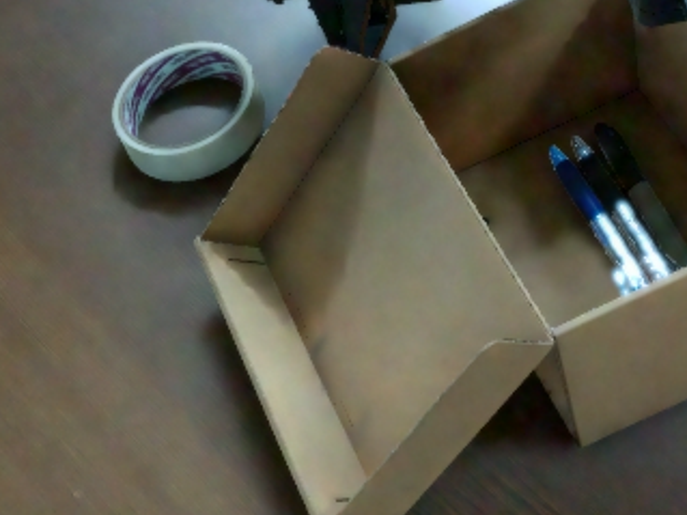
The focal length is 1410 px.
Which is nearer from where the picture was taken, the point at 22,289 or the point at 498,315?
the point at 498,315

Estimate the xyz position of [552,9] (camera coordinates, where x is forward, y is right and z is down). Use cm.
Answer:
(73.1, 10.6, -12.6)

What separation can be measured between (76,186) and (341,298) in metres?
0.226

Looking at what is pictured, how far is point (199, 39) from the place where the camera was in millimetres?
911

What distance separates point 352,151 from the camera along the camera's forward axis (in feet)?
2.395

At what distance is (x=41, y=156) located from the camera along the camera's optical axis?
0.883m

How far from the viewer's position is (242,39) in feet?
2.958

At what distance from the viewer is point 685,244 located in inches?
28.24

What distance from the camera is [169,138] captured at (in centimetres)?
86.6

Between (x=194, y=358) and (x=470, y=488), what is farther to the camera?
(x=194, y=358)

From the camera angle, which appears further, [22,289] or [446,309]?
[22,289]

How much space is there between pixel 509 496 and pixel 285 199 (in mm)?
205

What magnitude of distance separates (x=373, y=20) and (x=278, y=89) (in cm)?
8.8

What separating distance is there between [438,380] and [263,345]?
0.109 metres

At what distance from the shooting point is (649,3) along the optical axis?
20.52 inches

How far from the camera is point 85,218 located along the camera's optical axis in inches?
33.19

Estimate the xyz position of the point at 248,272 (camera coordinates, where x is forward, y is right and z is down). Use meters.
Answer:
(0.761, -0.051, 0.008)
